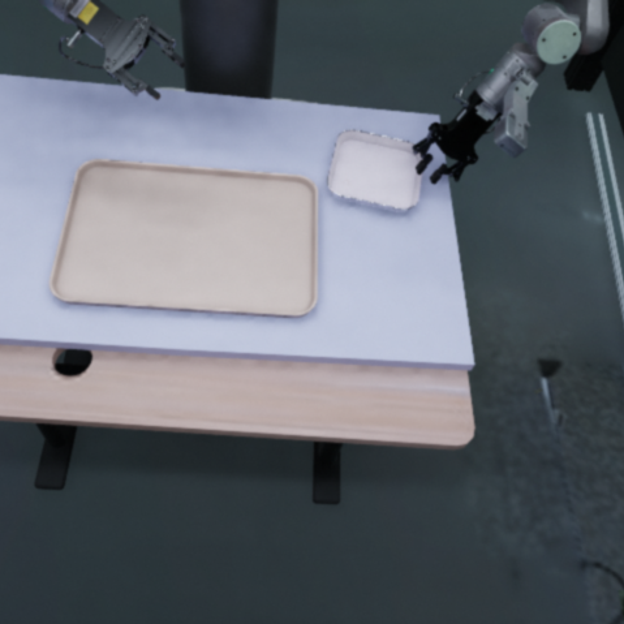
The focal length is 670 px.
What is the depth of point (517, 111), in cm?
91.4
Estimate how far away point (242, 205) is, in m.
1.05
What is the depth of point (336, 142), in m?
1.11
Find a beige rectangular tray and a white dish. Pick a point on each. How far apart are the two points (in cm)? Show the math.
Beige rectangular tray: at (222, 222), depth ≈ 102.7 cm
White dish: at (361, 181), depth ≈ 109.8 cm
Gap across the image ≈ 23.1 cm
Depth gap = 109.8 − 102.7 = 7.1 cm
Straight-line distance = √(gap across the image² + depth gap²) = √(23.1² + 7.1²) = 24.2 cm
